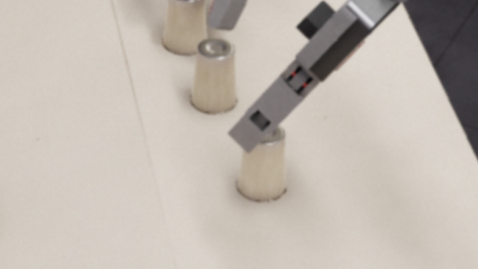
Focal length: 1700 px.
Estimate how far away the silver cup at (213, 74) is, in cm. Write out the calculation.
True span ≈ 9.7 cm
Edge pixels: (213, 38), (213, 114)
Apparent span = 114 − 38 = 76 px
Distance from the camera = focal length × true span / apparent span = 1700 × 9.7 / 76 = 217.0 cm
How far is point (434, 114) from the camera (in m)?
2.19
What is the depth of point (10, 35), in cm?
224.0
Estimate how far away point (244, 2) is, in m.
2.20
